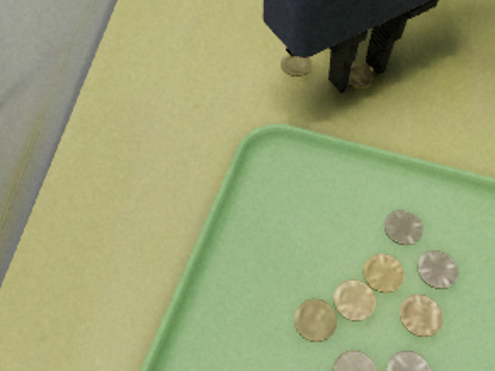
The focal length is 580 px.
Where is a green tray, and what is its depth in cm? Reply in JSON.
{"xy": [298, 196], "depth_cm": 37.4}
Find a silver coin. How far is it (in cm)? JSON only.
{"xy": [402, 232], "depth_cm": 35.7}
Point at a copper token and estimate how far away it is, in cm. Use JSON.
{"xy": [426, 315], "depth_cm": 32.6}
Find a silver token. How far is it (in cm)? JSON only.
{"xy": [439, 264], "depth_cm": 34.5}
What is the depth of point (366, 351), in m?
0.316
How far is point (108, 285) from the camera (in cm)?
33.9
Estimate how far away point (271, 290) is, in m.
0.336
